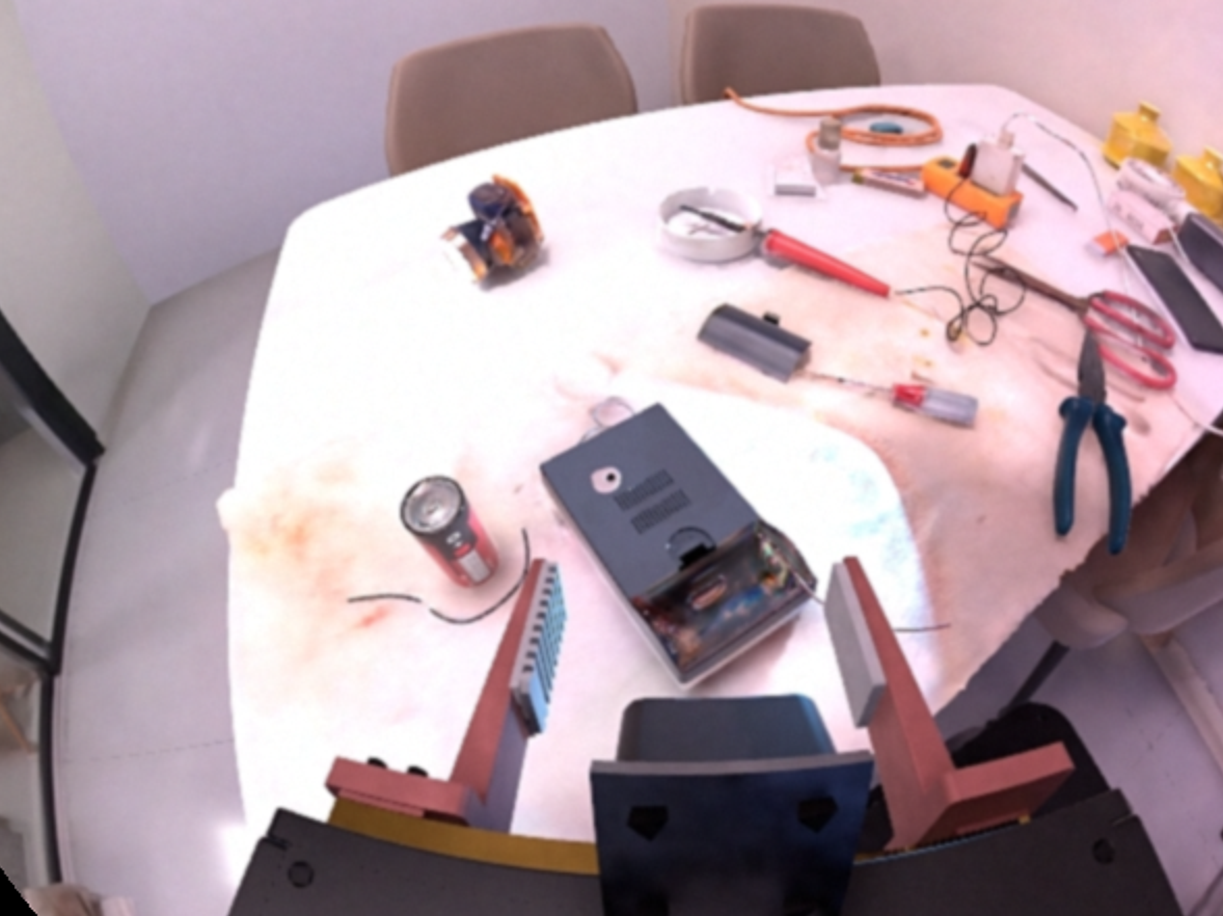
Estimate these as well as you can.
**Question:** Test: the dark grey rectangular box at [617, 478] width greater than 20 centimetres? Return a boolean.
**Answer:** false

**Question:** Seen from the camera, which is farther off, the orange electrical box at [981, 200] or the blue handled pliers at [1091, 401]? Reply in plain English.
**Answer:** Between the orange electrical box at [981, 200] and the blue handled pliers at [1091, 401], the one lying at greater depth is the orange electrical box.

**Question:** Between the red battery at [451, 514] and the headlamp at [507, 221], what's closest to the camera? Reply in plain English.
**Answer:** From the camera's viewpoint, the closer of the red battery at [451, 514] and the headlamp at [507, 221] is the red battery.

